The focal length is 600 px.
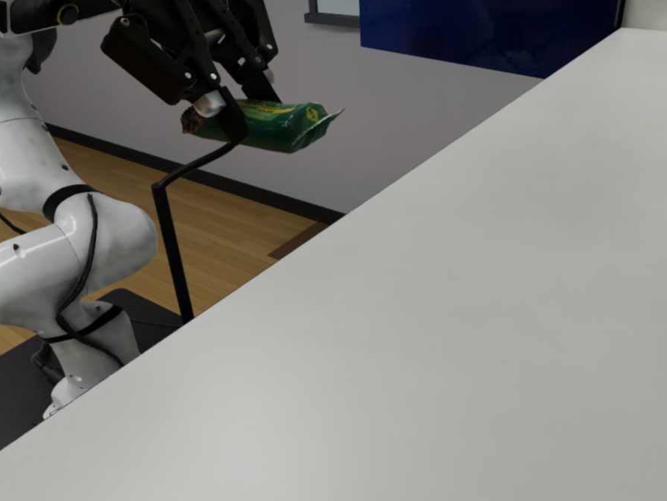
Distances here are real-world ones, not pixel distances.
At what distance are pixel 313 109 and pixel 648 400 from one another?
10.73 inches

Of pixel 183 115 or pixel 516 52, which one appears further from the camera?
pixel 516 52

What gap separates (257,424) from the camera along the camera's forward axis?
222 mm

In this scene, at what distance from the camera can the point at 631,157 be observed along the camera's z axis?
1.322 feet

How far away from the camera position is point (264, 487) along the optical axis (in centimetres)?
19.9

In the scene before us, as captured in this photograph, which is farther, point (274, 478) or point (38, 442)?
point (38, 442)

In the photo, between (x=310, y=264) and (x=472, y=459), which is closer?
(x=472, y=459)

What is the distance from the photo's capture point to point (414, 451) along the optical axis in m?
0.207

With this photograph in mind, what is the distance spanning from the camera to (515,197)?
362mm

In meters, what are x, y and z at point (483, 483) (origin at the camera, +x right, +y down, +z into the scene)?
(0.048, 0.075, 0.195)

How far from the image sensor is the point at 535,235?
32.4 centimetres

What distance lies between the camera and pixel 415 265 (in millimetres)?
306

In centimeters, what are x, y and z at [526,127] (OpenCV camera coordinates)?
(14.9, -9.4, 46.0)

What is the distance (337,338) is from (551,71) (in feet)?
2.233

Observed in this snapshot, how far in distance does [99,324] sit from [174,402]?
704 mm

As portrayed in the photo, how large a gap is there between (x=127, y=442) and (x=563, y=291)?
19.7 cm

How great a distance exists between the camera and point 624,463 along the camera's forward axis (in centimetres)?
19.7
